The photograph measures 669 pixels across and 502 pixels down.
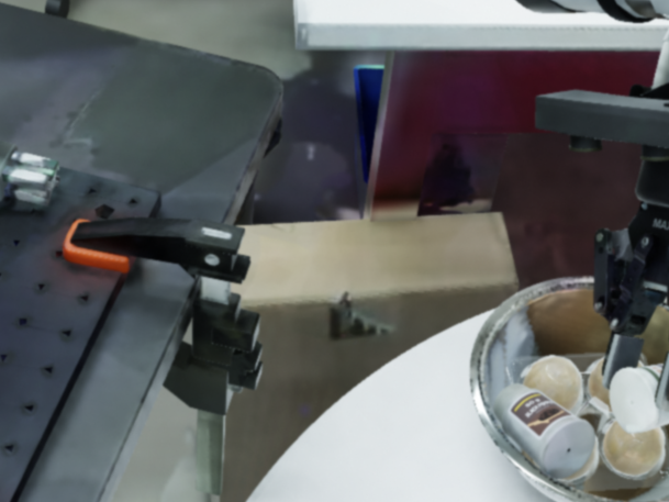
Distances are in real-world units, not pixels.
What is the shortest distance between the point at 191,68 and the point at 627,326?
334 mm

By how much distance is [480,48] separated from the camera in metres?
1.337

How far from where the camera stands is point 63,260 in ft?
2.592

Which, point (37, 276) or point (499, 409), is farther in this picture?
point (499, 409)

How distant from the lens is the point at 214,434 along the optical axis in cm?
91.2

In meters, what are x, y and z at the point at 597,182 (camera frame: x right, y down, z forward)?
(0.426, -0.111, 2.250)

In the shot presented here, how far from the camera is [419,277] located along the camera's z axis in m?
1.467

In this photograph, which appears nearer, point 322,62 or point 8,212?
point 8,212

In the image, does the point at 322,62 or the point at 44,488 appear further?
the point at 322,62

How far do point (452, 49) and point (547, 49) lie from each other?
94 mm

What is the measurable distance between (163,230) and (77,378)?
0.093 meters

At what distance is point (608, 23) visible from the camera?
1328 millimetres

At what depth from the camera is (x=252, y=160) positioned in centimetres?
87.4

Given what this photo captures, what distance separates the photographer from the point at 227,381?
858 mm

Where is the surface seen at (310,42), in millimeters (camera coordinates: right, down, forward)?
(-23, -197, 1312)

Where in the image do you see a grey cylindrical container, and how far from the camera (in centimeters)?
(573, 435), 91.1 centimeters

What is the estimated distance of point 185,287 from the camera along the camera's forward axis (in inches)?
31.51

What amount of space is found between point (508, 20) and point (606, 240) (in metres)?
0.448

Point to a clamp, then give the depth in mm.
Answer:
(231, 349), 832 mm
